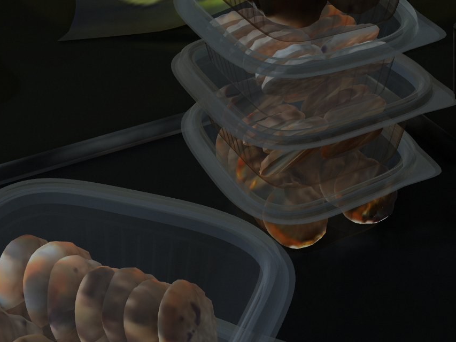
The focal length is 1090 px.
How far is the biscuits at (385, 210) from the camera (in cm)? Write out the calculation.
True span ≈ 2.2 cm
Opposite edges: (376, 222), (397, 196)
Apparent span = sqrt((397 - 376)^2 + (222 - 196)^2) = 33 px
Depth = focal length * true span / apparent span = 1090 * 2.2 / 33 = 72.7 cm
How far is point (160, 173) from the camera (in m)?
0.752
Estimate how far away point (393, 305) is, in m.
0.633
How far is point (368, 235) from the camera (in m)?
0.688
